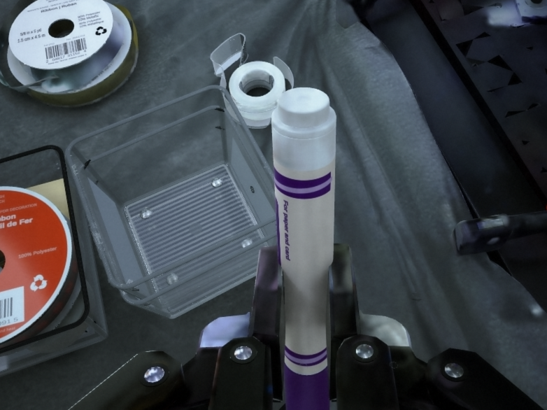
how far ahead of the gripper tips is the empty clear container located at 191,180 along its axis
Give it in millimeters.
roughly 221 millimeters
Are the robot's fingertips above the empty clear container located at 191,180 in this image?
nope
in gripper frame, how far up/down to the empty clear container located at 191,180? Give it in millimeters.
down by 90 millimeters
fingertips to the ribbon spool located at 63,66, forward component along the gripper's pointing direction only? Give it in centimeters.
roughly 29.0 centimeters
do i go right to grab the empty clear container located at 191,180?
nope
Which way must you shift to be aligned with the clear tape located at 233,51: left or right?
left
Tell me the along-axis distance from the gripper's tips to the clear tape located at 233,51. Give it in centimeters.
roughly 34.2 centimeters
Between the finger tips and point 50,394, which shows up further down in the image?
point 50,394
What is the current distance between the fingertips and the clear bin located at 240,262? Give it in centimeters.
roughly 18.1 centimeters
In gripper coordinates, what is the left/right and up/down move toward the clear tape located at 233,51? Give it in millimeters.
left by 64 millimeters, down by 33 millimeters
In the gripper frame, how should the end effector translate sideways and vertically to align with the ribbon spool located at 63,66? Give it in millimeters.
left by 186 millimeters, down by 30 millimeters
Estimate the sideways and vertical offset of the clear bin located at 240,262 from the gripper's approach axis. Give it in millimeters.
left by 40 millimeters, down by 102 millimeters
